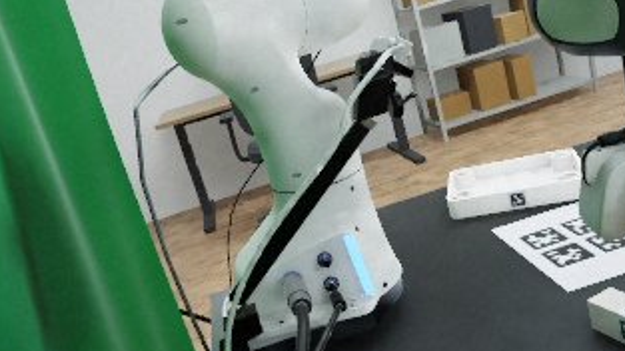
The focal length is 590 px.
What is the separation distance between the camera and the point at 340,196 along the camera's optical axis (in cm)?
65.6

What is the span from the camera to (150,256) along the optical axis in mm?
1925

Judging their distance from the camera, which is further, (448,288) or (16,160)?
(16,160)

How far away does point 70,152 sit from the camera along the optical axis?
157.0cm

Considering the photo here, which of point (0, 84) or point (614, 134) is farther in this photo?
point (0, 84)

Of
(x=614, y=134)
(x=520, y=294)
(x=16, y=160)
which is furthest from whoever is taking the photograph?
(x=16, y=160)

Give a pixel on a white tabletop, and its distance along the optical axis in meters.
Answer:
(534,190), 0.877 meters

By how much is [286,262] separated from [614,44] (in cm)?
39.0

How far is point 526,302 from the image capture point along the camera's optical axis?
2.146ft

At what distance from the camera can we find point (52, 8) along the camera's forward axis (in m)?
1.667

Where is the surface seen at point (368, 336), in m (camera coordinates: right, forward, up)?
(0.064, 0.682, -0.183)

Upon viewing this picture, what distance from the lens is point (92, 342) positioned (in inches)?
50.50

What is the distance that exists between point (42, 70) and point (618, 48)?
1457 mm

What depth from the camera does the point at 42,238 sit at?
1.198 meters

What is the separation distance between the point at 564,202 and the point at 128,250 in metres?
1.290

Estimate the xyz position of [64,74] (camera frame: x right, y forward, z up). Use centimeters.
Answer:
(-67.9, 164.6, 27.8)

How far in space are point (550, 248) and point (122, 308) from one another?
119.5cm

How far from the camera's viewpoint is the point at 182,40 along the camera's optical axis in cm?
56.7
